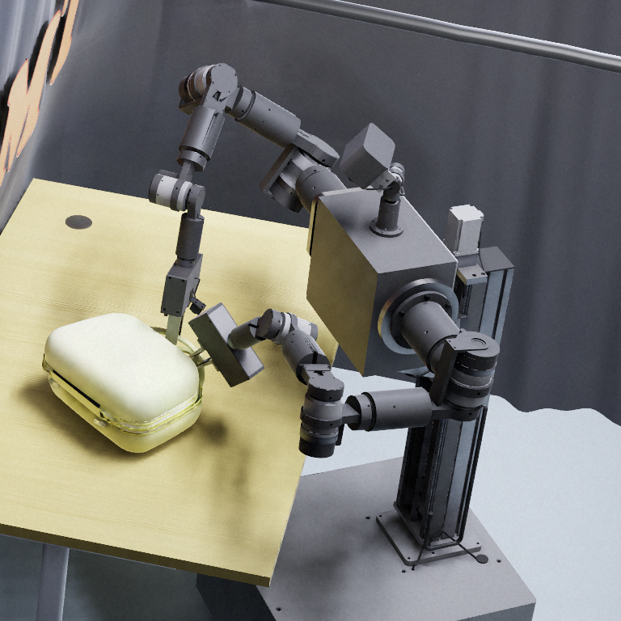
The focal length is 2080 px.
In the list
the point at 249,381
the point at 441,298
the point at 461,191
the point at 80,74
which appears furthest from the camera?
the point at 461,191

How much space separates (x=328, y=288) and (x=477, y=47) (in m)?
1.076

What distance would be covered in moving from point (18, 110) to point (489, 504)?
6.040ft

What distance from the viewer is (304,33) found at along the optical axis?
5072 millimetres

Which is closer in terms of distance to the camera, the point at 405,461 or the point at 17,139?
the point at 17,139

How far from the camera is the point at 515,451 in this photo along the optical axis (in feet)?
17.944

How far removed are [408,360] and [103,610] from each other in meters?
1.128

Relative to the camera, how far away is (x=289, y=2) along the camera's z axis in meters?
2.769

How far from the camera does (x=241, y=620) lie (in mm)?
4583

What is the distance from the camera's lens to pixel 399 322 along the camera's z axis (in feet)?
13.102

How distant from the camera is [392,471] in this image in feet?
15.883

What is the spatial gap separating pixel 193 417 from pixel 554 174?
4.747 ft

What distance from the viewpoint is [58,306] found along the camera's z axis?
4.491m

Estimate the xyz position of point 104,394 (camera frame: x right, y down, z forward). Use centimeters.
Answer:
(-39.9, 16.2, 403.9)

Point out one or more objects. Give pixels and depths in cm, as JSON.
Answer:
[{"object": "pale yellow toiletry case", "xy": [123, 382], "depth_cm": 403.1}]

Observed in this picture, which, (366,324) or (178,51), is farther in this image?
(178,51)

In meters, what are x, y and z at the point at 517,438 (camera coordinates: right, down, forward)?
(0.547, 0.339, 5.516)

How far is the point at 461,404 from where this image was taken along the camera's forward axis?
151.74 inches
